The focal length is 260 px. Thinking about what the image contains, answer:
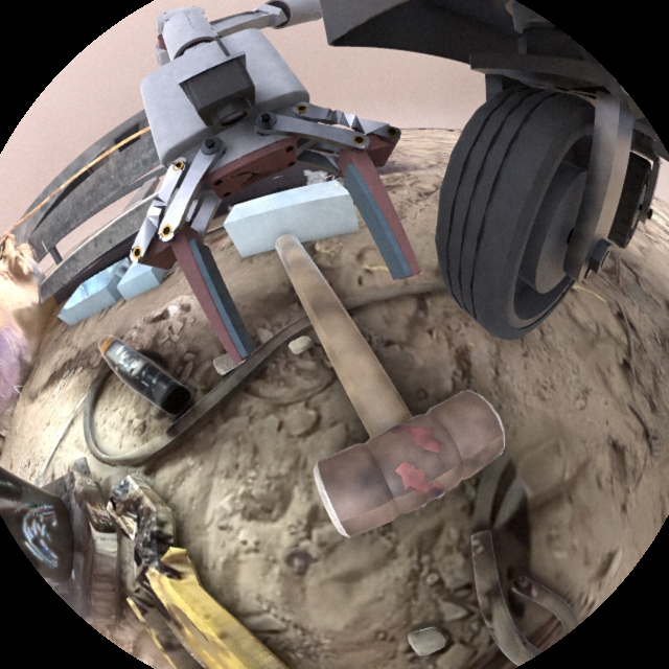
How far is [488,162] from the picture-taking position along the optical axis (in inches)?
2.93

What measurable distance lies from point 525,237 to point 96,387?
39.2 cm

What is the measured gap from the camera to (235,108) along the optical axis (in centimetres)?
6.7

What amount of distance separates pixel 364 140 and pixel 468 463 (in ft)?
0.516

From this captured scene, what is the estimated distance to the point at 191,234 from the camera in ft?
0.355

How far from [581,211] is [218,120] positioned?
16.6 cm

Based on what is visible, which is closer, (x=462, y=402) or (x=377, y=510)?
(x=377, y=510)

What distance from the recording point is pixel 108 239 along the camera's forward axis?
1.089ft

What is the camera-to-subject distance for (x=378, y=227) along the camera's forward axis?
0.368 feet

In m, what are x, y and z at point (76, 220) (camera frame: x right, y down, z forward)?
(-0.494, -0.220, 0.291)

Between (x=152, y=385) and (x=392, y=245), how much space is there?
198mm

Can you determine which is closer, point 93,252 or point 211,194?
point 211,194

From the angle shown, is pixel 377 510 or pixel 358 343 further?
pixel 358 343

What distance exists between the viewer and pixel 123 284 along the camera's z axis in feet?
1.049

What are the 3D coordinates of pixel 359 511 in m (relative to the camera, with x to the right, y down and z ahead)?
(0.010, 0.075, 0.093)

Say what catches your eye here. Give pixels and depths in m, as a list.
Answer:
- wooden handled hammer (459,443): 0.103 m
- pale blue box (259,233): 0.318 m

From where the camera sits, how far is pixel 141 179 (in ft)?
2.606

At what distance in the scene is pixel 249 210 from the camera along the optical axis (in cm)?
31.3
